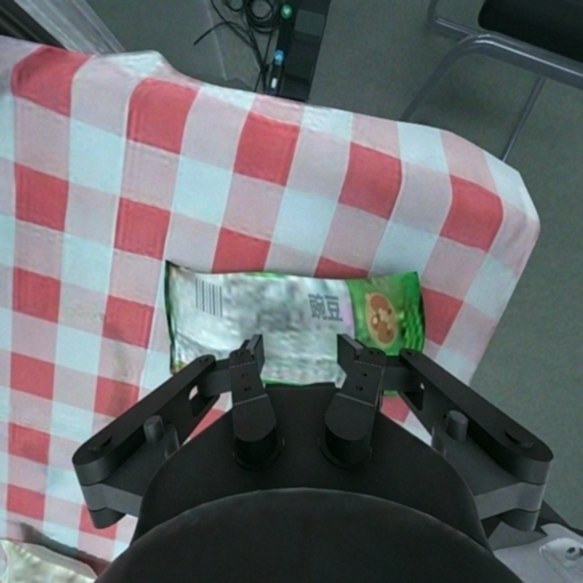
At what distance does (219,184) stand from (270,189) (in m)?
0.04

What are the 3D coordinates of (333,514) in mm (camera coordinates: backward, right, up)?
(-21, 5, -25)

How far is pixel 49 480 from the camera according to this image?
0.651 feet

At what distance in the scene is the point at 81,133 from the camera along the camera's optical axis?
13.8 cm

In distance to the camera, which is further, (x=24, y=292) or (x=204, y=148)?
(x=24, y=292)

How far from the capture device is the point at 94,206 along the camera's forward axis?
0.484ft

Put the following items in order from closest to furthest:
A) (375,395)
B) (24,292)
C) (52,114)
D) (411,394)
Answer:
(375,395)
(411,394)
(52,114)
(24,292)

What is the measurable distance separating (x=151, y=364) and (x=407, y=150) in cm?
29.0

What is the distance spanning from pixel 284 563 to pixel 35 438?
0.33 meters

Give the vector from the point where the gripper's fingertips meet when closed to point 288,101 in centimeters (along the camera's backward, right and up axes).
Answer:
(-1.0, -0.9, 20.1)

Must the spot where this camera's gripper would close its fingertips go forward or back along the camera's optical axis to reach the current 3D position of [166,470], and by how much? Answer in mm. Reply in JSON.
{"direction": "back", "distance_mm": 99}

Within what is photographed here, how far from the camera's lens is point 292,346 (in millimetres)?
136

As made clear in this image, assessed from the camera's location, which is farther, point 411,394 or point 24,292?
point 24,292

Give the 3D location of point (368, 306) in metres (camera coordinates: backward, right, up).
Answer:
(-0.132, 0.054, -0.011)

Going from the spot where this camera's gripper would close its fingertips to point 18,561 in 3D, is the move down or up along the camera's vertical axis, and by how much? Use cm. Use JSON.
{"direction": "down", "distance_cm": 24.4}

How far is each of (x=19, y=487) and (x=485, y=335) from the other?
0.49 meters

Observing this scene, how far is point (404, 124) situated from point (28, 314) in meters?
0.38

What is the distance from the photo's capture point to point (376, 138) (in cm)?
15.6

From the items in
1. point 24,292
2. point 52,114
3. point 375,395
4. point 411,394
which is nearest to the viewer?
point 375,395

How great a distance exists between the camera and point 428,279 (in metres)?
0.15

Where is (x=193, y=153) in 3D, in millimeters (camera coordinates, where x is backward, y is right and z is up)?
(-139, -72, 102)

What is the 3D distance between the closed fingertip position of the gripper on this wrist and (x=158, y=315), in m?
0.12

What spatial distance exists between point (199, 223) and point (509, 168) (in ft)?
0.90

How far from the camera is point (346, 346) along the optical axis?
0.386 ft

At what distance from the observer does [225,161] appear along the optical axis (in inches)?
5.47

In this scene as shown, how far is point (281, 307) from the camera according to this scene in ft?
0.44

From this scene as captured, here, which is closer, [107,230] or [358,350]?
[358,350]
